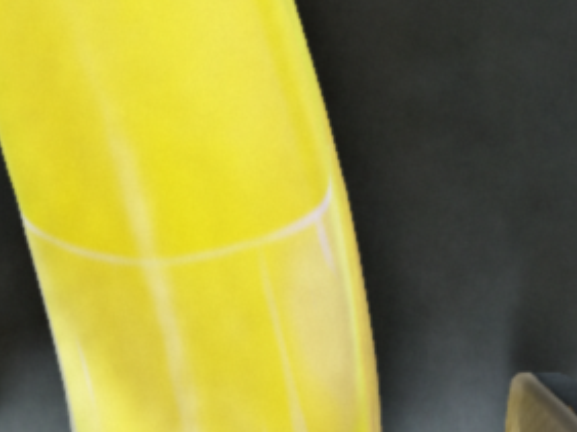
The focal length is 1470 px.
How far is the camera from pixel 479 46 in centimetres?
16.7

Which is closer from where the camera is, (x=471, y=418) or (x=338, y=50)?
(x=338, y=50)

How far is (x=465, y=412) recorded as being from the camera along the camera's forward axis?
189 millimetres

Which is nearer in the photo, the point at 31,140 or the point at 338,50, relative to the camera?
the point at 31,140

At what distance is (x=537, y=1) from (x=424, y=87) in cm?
1.6

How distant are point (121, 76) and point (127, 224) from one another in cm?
1.4

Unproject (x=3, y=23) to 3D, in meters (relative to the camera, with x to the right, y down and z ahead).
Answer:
(-0.026, -0.017, 0.133)

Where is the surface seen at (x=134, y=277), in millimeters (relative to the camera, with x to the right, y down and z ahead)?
(-15, 6, 138)

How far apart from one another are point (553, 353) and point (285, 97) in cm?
6.3

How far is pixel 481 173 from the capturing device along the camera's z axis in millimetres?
174

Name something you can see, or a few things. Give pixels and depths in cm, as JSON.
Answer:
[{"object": "yellow banana", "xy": [209, 60], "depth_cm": 13.4}]

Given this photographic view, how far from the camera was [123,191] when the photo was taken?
0.442 feet

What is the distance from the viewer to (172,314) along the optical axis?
13.9 cm

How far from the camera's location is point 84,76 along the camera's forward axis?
131 mm

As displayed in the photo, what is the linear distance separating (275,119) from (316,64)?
0.030 metres

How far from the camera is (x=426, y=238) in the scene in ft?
0.583

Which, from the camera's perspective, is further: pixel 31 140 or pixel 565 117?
pixel 565 117

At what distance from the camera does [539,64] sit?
16.8 centimetres
